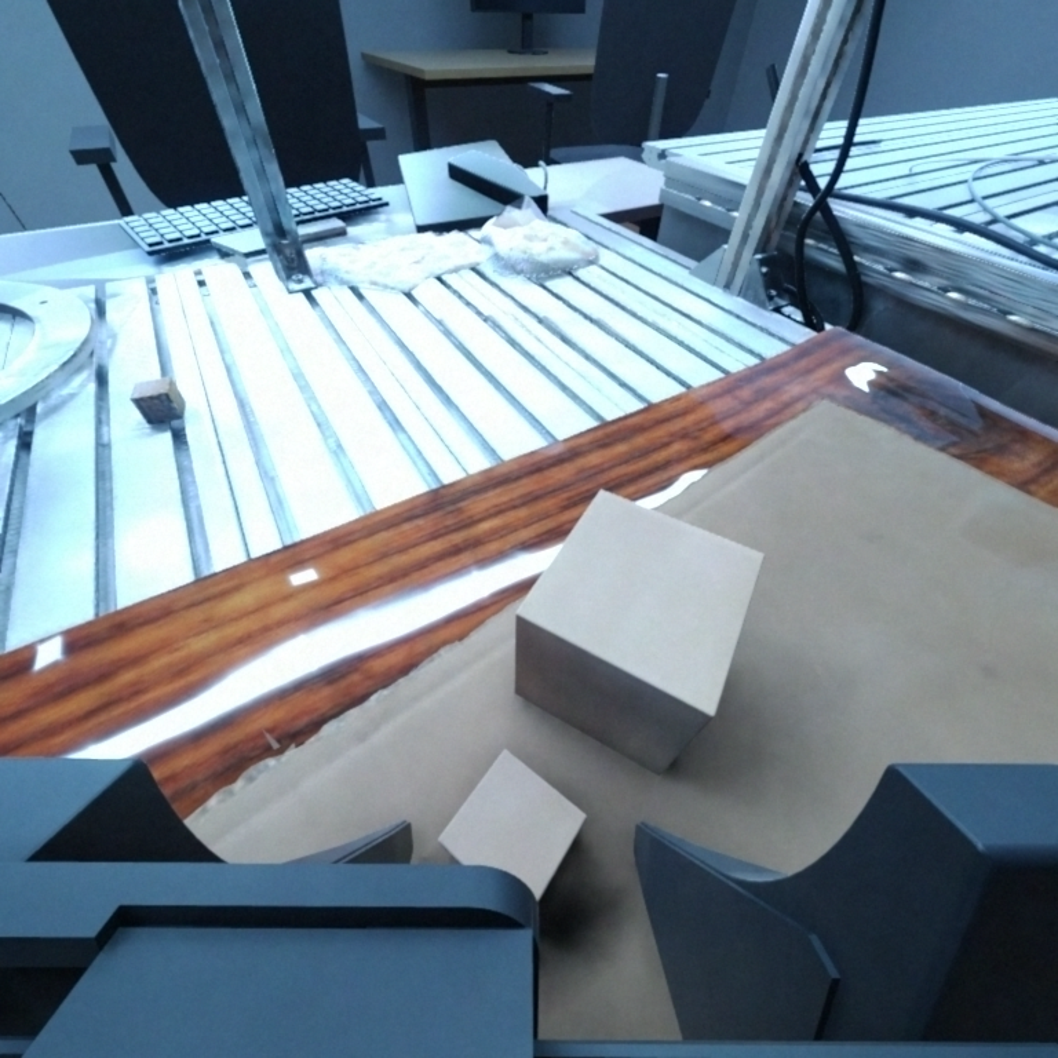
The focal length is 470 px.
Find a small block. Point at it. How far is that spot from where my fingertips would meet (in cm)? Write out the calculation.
Where the fingertips would meet: at (523, 833), depth ~ 14.0 cm
Small block: at (528, 839), depth ~ 12.4 cm
Ahead = object depth - fingertip depth = 12.4 - 14.0 = -1.6 cm
Right of the fingertips ~ 0.1 cm
Down from the fingertips ~ -0.9 cm
Straight-line distance = sqrt(ahead**2 + right**2 + down**2) = sqrt((-1.6)**2 + 0.1**2 + (-0.9)**2) = 1.8 cm
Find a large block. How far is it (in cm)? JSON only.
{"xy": [617, 644], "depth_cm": 12.9}
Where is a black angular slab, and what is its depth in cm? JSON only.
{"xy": [509, 178], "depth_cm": 57.7}
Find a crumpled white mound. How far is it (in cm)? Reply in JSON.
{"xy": [553, 244], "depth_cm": 47.7}
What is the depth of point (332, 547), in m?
0.233
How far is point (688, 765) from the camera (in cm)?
16.2
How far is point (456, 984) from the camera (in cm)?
3.0
